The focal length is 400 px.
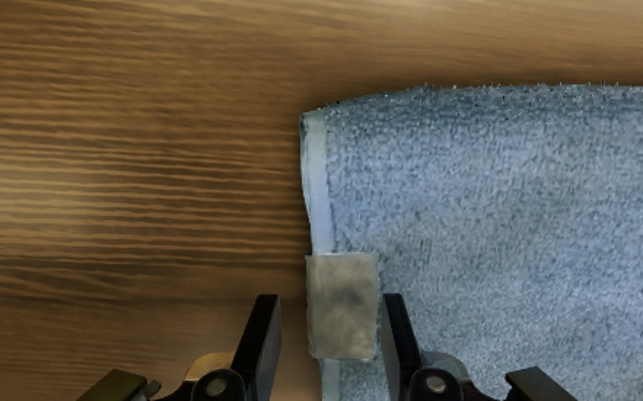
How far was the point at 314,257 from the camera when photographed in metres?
0.15

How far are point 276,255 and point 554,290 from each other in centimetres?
10.8

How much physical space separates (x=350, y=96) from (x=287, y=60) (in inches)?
0.96

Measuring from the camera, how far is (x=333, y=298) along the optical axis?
6.12 inches

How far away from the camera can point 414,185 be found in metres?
0.14

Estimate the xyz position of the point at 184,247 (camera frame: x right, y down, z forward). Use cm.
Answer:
(-5.3, 1.8, 15.9)

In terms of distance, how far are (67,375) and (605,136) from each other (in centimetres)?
23.5

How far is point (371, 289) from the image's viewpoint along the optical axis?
0.15 m

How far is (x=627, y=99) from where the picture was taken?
0.416 feet

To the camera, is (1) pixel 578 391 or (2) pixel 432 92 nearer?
(2) pixel 432 92

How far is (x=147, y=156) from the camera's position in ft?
0.49

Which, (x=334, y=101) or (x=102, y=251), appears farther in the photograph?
(x=102, y=251)

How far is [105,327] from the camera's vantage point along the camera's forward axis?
0.564 ft

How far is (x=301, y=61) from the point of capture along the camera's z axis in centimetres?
13.5

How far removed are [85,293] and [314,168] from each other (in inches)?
4.33

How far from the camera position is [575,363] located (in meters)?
0.16

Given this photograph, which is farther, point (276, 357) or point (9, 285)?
point (9, 285)

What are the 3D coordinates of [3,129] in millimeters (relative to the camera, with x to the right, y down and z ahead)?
(-113, -26, 147)

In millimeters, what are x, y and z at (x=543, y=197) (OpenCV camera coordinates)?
(79, -1, 137)

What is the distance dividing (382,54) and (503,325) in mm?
114

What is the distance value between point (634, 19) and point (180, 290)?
0.19 m
